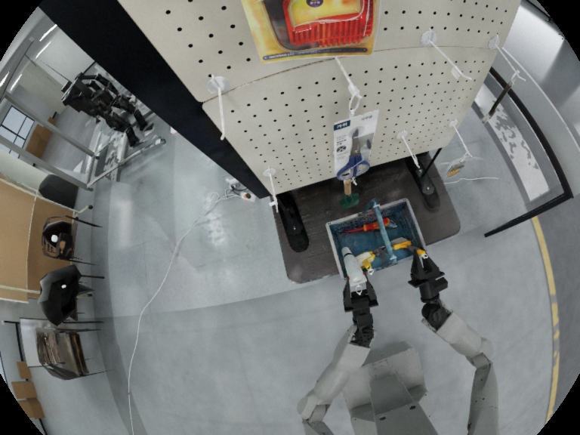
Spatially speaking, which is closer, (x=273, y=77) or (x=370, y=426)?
(x=273, y=77)

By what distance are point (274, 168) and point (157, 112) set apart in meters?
0.30

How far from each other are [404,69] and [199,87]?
34.1 cm

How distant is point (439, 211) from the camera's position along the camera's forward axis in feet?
2.60

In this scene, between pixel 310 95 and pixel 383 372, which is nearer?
pixel 310 95

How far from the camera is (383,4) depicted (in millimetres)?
186

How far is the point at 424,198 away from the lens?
822mm

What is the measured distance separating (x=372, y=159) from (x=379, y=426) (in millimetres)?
919

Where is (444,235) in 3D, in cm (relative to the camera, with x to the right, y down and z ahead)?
(62.1, 7.1, 76.4)

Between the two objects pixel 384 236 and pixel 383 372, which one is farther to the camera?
pixel 383 372

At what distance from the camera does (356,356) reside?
62.6cm

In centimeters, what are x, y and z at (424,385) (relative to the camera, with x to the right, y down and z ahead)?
(81.7, 102.4, 94.2)

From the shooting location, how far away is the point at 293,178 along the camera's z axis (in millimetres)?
608

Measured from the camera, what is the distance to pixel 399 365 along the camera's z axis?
102.9cm

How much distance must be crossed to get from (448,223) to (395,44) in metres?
0.77

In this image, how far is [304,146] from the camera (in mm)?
481

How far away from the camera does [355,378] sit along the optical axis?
1.06 m
